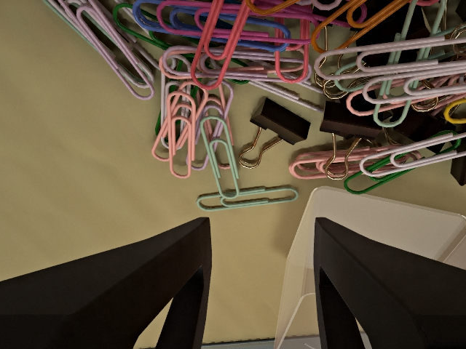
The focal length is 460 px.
how far forward along the approach axis is the binder clip at column 285, row 122 relative to the finger tips
A rough figure will do. Tell me briefly. -> 6 centimeters ahead.
Should you shift left or right to be lined up with the surface at column 227, row 59? Tell me briefly. -> Going by the photo, left.
Which way, and how far, should the hand shift sideways to be centered on the surface at column 137, row 208? A rough figure will do. Tell me briefly. -> Around 6 centimeters left.
how far ahead of the gripper tips is the surface at column 137, row 208 along its axis
A rough figure will do. Tell me briefly. -> It's 10 centimeters.
